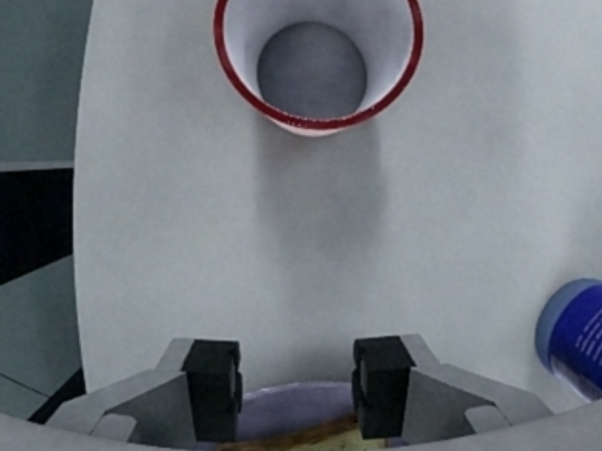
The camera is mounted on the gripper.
gap fingertips the red mug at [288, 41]:
0.18 m
the surface at [128, 346] along-axis offset from the jaw tips:
0.14 m
the surface at [128, 346] left-right relation to gripper:
left
sideways and up-down gripper shift to the surface at [288, 153]:
left by 0.00 m, up by 0.05 m
